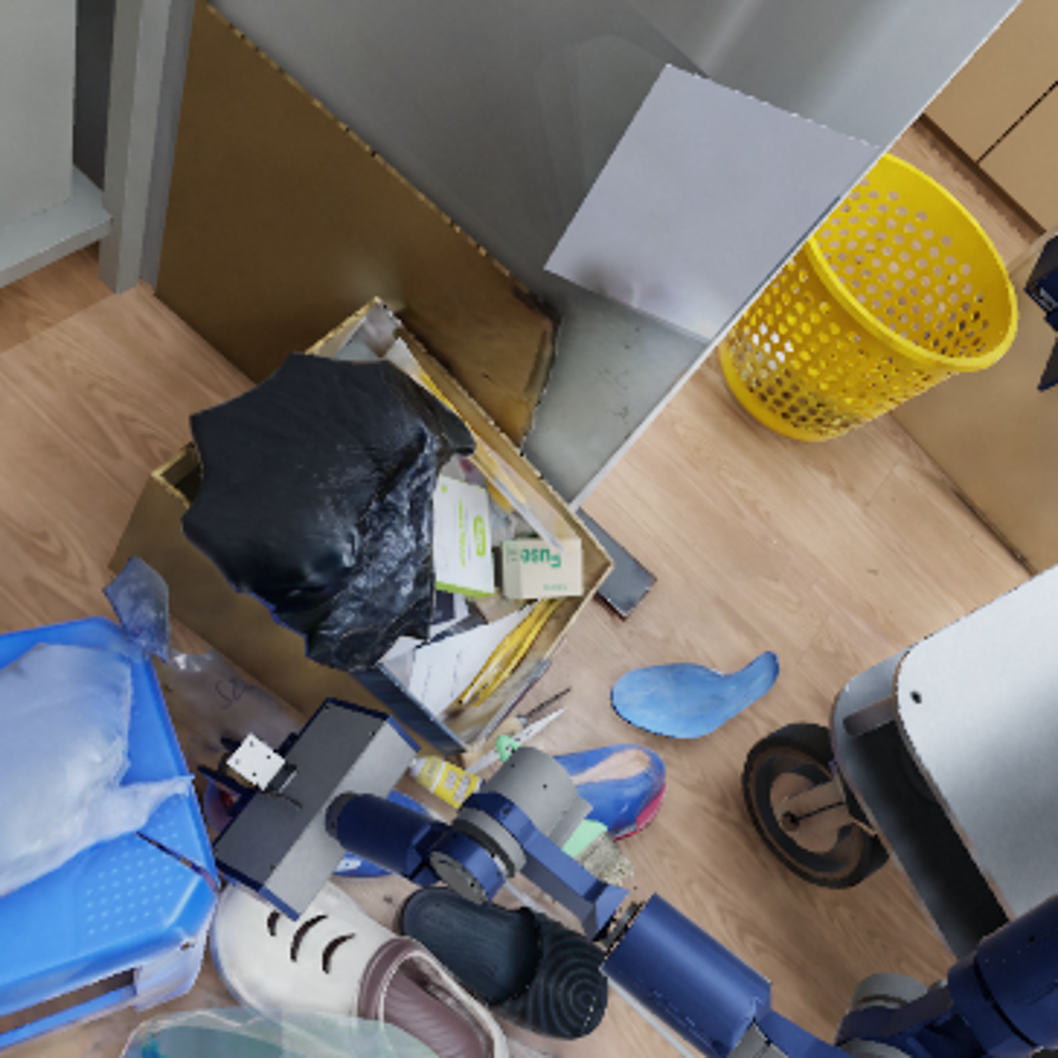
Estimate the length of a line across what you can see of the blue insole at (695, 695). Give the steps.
Real size ≈ 8.3 cm
Edges: (692, 663), (700, 734)
Size in the image = √((700 - 692)² + (734 - 663)²) = 71 px
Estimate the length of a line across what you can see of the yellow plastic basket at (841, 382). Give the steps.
Real size ≈ 39.1 cm
Edges: (781, 435), (973, 220)
Size in the image = √((973 - 781)² + (435 - 220)²) = 288 px
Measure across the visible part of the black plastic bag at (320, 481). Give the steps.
Real size ≈ 21.5 cm
Edges: (285, 627), (350, 360)
Size in the image = √((350 - 285)² + (627 - 360)²) = 275 px
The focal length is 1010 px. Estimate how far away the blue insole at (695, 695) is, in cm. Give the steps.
Distance from the camera = focal length · real size / size in the image = 1010 · 8.3 / 71 = 118.1 cm
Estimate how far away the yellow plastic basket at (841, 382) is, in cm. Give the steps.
Distance from the camera = focal length · real size / size in the image = 1010 · 39.1 / 288 = 137.1 cm
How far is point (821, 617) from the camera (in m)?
1.353
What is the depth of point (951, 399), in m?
1.510
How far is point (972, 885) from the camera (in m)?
0.900
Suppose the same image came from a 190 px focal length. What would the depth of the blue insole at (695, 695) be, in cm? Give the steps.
Distance from the camera = focal length · real size / size in the image = 190 · 8.3 / 71 = 22.2 cm
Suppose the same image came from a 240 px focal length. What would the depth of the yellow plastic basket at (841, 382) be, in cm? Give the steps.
Distance from the camera = focal length · real size / size in the image = 240 · 39.1 / 288 = 32.6 cm
